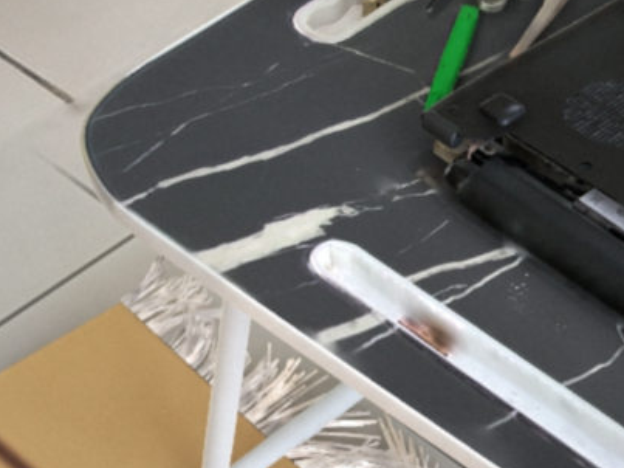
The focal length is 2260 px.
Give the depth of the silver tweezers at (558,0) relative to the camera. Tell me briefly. The estimated depth of the silver tweezers at (558,0) from the camera is 118.1 cm.
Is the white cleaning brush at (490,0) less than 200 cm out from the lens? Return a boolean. true
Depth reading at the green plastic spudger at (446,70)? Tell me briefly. Measured from the camera, the green plastic spudger at (446,70) is 115.1 cm away.
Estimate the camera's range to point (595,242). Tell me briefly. Along the camera's viewing axis, point (595,242) is 103.2 cm out.
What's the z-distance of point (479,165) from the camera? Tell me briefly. Relative to the camera, point (479,165) sits at a depth of 108.0 cm.
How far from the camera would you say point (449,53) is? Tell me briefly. Point (449,53) lies at roughly 116.0 cm from the camera.
